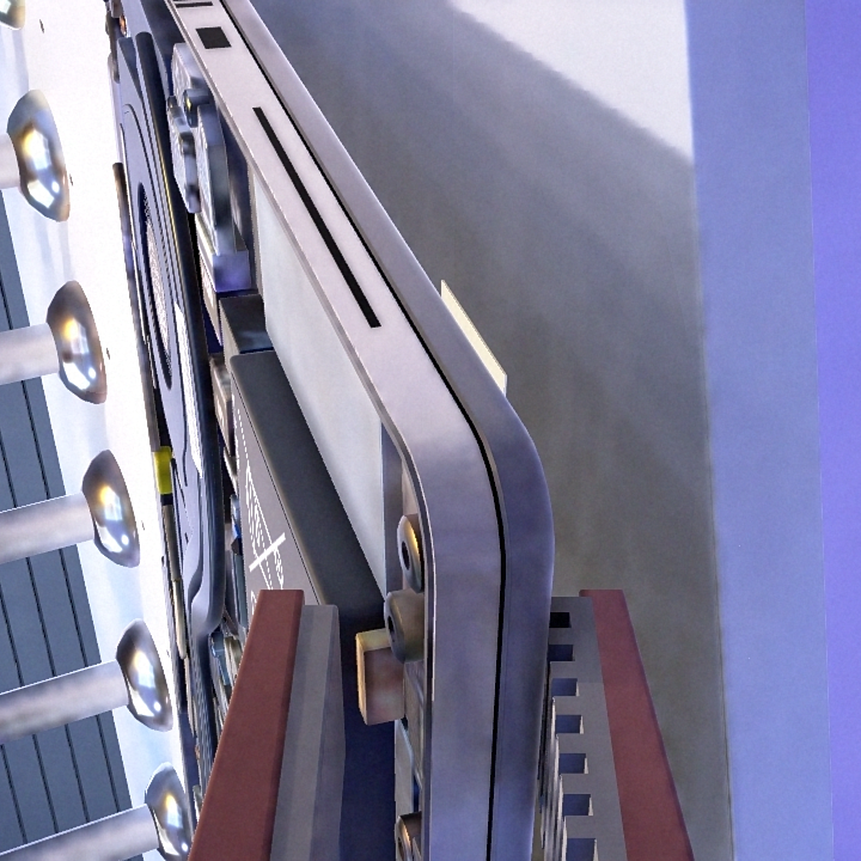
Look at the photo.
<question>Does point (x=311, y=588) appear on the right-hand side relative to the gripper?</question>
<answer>no</answer>
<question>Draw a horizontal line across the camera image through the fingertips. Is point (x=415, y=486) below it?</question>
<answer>no</answer>
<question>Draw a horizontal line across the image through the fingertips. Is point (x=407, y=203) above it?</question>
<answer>yes</answer>
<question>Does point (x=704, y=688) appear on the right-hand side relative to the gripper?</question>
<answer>yes</answer>
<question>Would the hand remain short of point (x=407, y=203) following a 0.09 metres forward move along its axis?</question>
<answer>yes</answer>
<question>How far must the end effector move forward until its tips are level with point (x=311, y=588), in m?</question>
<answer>about 0.014 metres</answer>
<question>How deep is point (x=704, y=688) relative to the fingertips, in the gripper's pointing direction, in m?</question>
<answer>about 0.053 metres</answer>
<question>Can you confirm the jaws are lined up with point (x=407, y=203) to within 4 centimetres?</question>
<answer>yes</answer>
